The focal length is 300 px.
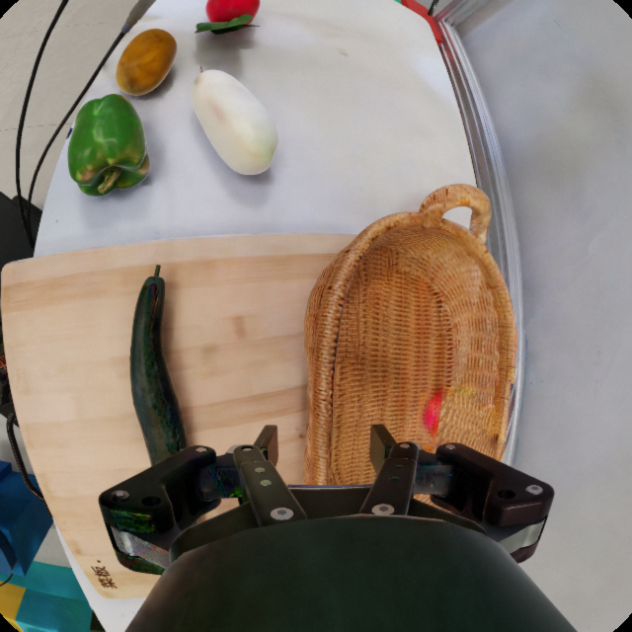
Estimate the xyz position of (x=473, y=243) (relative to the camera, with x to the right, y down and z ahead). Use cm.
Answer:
(17.4, -8.0, 29.3)

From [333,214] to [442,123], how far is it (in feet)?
1.083

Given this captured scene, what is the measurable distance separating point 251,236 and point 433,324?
22.6 centimetres

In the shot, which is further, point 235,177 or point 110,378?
point 235,177

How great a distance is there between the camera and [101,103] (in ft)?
0.531

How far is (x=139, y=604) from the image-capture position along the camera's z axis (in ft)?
0.620

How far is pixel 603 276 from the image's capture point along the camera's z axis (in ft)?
1.184

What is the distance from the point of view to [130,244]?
0.214 metres

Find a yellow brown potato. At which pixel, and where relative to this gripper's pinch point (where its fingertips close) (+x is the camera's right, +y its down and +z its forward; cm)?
(145, 55), offset (-17.4, -33.1, 1.9)

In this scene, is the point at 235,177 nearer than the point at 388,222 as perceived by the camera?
No

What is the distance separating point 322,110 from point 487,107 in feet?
1.932

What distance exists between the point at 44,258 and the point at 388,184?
15.40 inches

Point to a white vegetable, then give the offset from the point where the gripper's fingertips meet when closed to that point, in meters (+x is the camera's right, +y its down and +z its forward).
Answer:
[242,150], offset (-0.068, -0.215, 0.064)

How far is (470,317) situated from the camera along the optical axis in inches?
13.36

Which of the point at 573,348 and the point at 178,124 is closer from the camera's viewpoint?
the point at 178,124

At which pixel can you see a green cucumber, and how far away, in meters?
(149,410), 0.184 meters

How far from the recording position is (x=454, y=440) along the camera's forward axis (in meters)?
0.332

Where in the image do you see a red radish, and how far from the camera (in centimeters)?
(236, 14), 23.5 centimeters

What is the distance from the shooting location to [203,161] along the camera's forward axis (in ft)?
0.852

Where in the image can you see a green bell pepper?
(108,139)

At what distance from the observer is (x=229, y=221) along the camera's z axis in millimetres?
270

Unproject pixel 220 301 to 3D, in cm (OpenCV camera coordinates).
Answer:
(-8.1, -1.2, 24.5)
